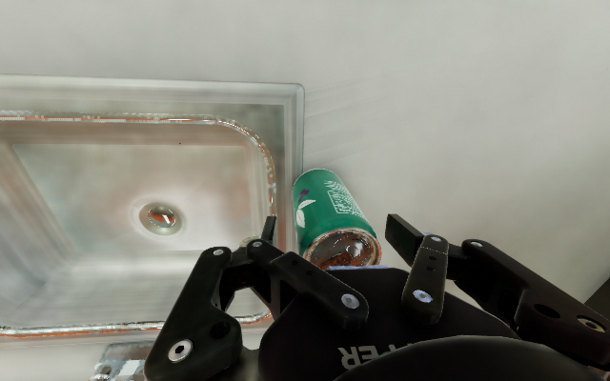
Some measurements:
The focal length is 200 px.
1. How much should the hand move in the plane perpendicular to the gripper's axis to point right at point 547,43?
right: 7.7 in / up: 5.7 in
2. Estimate how far from the lens point 148,93 is.
6.8 in
3. Along the viewing direction, how far away is point 573,211?
10.6 in
